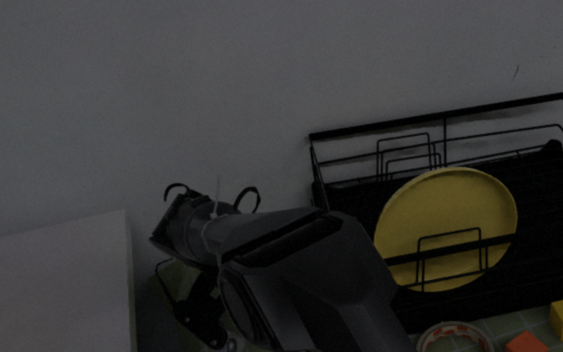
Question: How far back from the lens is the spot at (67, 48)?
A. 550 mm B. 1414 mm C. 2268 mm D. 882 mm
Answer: D. 882 mm

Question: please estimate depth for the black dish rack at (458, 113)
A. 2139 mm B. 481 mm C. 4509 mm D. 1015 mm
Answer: D. 1015 mm

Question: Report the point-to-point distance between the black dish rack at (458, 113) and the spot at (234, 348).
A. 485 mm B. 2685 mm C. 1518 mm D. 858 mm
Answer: A. 485 mm

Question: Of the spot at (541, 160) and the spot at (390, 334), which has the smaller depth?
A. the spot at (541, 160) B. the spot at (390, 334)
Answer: B. the spot at (390, 334)

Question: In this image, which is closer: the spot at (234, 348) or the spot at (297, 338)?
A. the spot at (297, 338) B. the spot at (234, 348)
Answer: A. the spot at (297, 338)

